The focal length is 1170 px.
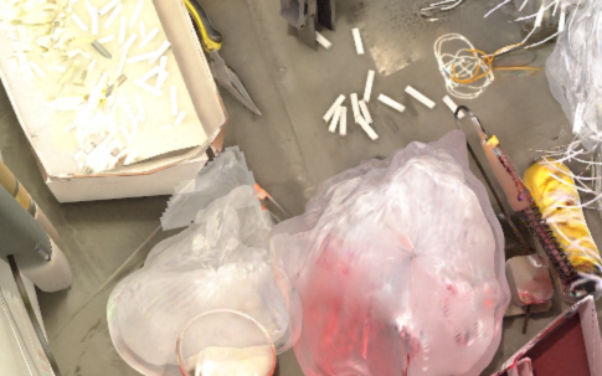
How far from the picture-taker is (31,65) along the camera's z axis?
1.235 meters

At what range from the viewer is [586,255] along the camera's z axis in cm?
134.7

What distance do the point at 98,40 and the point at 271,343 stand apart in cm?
38.4

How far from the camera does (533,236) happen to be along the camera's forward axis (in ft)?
4.592

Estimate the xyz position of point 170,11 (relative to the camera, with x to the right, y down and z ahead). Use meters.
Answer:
(-0.139, -0.188, 1.250)

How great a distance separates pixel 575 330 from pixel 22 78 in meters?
0.677

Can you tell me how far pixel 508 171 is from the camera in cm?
128.0

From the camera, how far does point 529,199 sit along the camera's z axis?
1294mm

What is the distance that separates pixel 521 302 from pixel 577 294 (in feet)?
0.228

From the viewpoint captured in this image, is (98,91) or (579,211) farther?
(579,211)

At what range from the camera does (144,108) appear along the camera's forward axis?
1244 millimetres

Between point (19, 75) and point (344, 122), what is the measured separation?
395mm

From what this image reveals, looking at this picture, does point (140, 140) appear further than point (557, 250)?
No

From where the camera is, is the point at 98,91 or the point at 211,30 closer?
the point at 98,91

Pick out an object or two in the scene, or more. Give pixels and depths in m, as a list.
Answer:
- soldering iron (504, 164): 1.278 m
- yellow black pliers (217, 63): 1.402 m

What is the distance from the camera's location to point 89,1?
1.273 metres

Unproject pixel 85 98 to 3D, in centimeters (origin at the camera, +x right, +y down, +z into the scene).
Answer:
(-22.8, -9.4, 123.2)

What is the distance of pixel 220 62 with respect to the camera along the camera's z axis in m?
1.402
